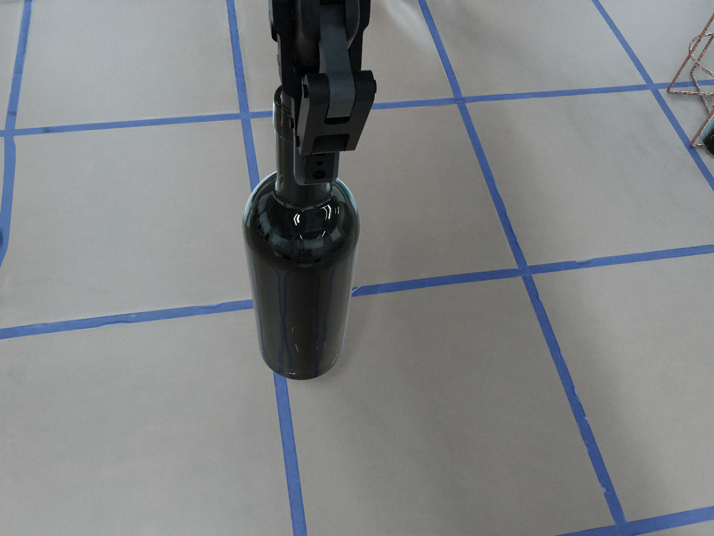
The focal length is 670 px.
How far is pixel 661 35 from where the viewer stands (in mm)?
870

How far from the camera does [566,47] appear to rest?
840 mm

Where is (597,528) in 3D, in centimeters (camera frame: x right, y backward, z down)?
(18.1, -50.3, 19.6)

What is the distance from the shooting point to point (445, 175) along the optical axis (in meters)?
0.70

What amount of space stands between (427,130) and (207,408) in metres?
0.39

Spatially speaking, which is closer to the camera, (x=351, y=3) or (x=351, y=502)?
(x=351, y=3)

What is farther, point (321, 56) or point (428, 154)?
point (428, 154)

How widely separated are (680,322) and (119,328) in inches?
19.82

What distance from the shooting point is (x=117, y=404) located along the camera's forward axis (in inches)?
20.89

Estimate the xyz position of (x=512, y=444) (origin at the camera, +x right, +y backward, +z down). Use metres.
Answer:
(0.125, -0.536, 0.142)

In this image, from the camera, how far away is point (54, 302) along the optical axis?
1.898ft

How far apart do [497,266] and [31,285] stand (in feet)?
1.39

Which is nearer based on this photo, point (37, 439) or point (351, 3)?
point (351, 3)

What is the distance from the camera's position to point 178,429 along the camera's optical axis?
0.52m

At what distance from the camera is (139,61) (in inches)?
30.11

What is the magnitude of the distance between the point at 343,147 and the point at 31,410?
0.38 metres

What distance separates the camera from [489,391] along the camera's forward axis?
1.842 ft
